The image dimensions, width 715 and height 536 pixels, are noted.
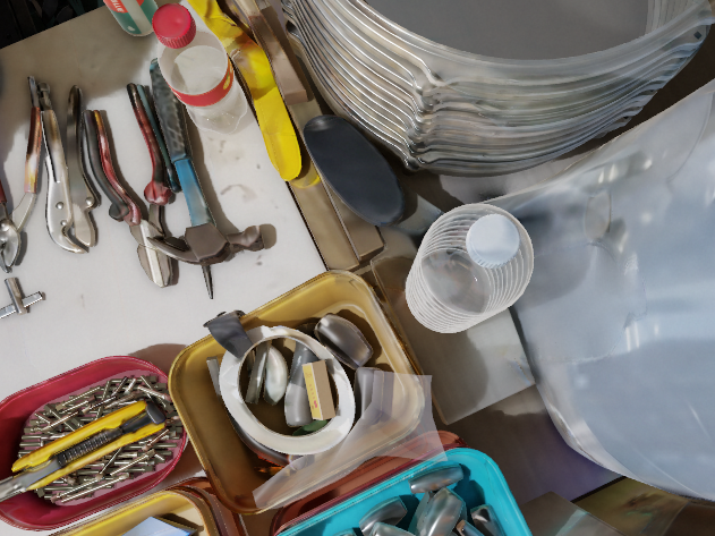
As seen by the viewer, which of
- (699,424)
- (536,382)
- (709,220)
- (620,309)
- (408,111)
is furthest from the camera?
(536,382)

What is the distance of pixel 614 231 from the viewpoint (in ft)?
1.601

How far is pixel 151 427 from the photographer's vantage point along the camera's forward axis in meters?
0.652

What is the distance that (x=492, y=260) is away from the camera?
16.09 inches

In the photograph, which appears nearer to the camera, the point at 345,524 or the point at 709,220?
the point at 709,220

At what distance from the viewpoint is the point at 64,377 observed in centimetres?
63.7

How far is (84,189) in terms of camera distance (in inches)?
28.02

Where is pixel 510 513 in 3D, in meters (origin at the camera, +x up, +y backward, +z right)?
(-0.193, -0.547, 0.120)

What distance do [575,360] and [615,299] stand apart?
0.304 ft

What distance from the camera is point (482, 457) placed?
548mm

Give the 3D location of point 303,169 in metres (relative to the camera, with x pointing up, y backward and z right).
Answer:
(0.097, -0.702, -0.054)

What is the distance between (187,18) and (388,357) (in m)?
0.328

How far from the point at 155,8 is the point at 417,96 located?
341 mm

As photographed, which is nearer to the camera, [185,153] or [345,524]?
[345,524]

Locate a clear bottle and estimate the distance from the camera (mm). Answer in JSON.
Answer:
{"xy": [210, 68], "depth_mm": 594}

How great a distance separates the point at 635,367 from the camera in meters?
0.467

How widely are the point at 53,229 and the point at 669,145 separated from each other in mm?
562

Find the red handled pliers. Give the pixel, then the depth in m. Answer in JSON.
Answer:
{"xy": [1, 219], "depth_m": 0.706}

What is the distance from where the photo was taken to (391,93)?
22.35 inches
